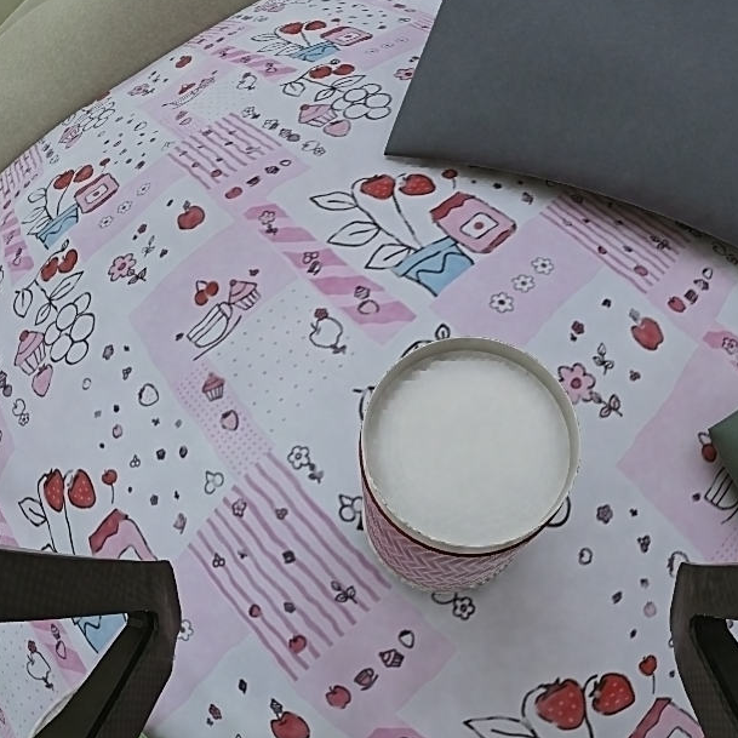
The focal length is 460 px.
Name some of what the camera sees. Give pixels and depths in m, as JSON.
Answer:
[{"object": "red ripple paper cup", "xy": [498, 456], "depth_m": 0.118}]

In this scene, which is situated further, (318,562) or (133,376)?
(133,376)

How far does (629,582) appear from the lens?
20.3 cm

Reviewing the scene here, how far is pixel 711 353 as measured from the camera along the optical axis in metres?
0.252

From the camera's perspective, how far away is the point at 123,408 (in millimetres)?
291

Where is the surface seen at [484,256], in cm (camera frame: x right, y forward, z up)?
(7.8, 30.6, 8.0)

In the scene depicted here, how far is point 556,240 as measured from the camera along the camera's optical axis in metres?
0.307

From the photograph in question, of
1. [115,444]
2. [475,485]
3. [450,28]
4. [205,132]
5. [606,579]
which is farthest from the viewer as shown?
[205,132]

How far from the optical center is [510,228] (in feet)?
1.034

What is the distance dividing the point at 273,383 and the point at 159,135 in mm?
344

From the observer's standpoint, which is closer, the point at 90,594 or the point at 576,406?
the point at 90,594

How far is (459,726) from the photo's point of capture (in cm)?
18.7

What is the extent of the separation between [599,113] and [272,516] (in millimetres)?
344

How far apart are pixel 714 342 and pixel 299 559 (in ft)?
1.000

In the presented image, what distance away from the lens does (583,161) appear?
28.5 centimetres

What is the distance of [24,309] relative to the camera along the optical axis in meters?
0.342

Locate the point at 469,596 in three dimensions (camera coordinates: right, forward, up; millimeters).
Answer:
(50, 212, -117)

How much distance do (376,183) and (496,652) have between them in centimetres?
33.7
